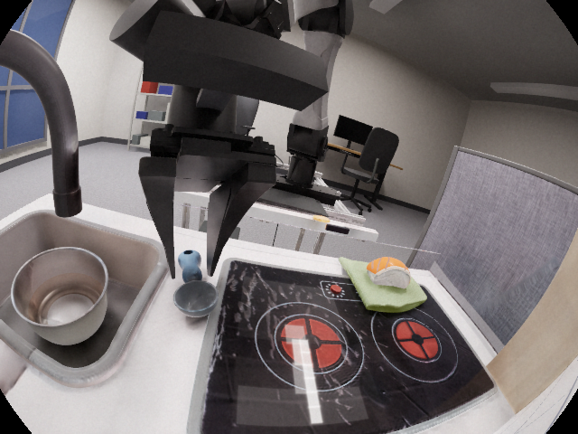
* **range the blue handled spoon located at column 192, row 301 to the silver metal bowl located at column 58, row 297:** 19 cm
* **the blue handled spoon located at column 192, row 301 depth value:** 17 cm
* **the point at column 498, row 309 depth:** 24 cm
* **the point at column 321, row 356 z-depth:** 15 cm
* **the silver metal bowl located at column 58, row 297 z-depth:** 16 cm
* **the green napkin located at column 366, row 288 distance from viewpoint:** 24 cm
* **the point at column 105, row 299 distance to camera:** 17 cm
